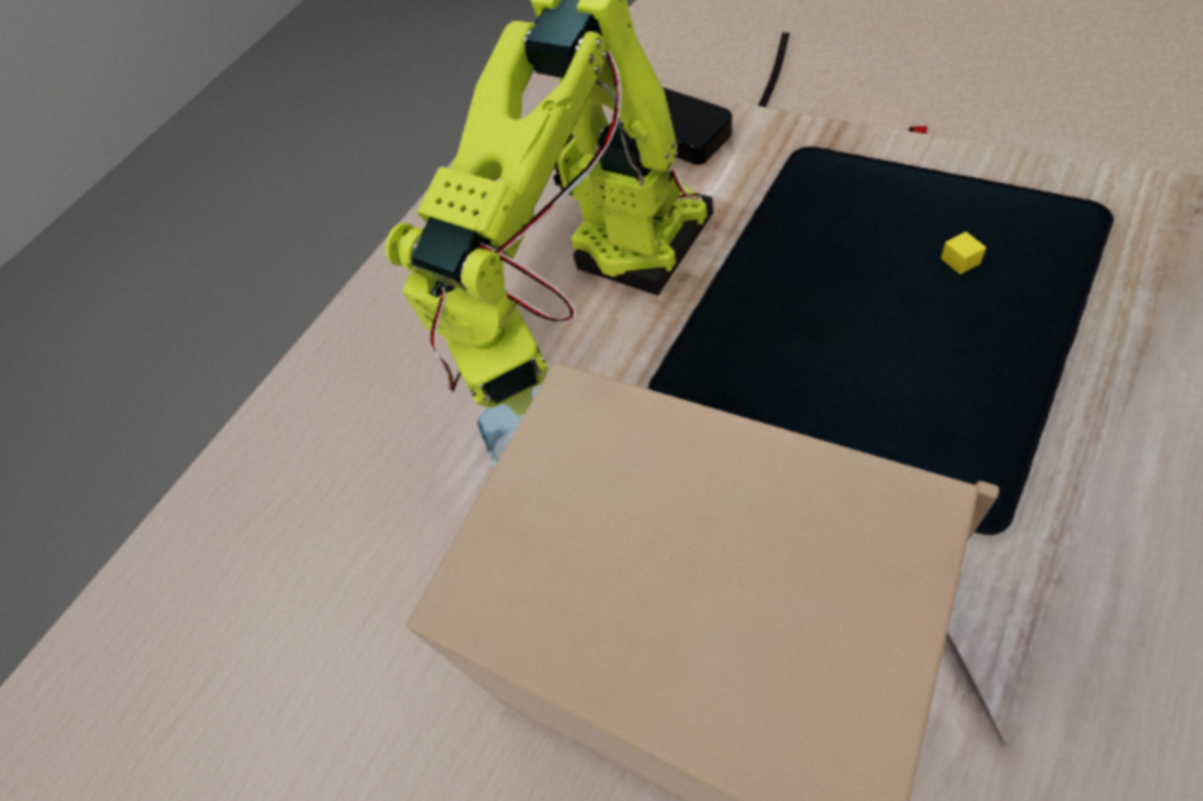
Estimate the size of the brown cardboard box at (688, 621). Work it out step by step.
True size: about 20.0 cm
Opposite edges: (446, 554), (933, 690)
Size in the image = sqrt((933 - 446)^2 + (690 - 554)^2) = 506 px
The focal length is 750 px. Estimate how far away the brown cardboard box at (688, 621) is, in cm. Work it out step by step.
Depth = focal length * true size / size in the image = 750 * 20.0 / 506 = 29.6 cm
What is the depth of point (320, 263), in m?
1.869
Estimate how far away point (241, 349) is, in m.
1.755
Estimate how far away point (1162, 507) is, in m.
0.429
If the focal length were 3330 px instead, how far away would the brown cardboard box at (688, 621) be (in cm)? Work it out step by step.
Depth = focal length * true size / size in the image = 3330 * 20.0 / 506 = 131.6 cm
